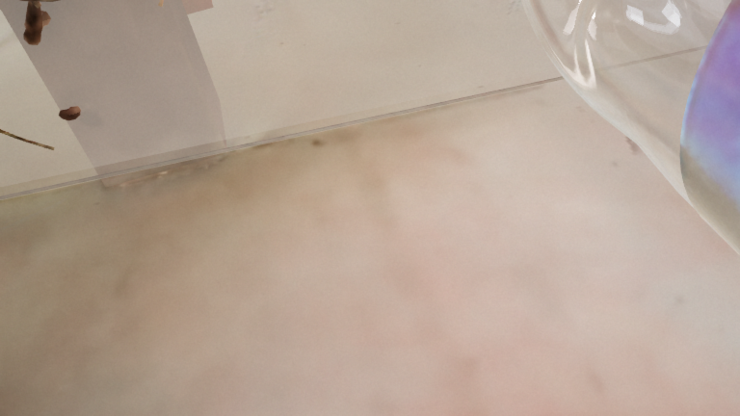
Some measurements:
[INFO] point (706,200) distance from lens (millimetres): 127
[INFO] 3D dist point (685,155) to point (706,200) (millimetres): 10
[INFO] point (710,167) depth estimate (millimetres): 119
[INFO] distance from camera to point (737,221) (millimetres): 118
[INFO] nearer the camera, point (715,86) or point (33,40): point (715,86)
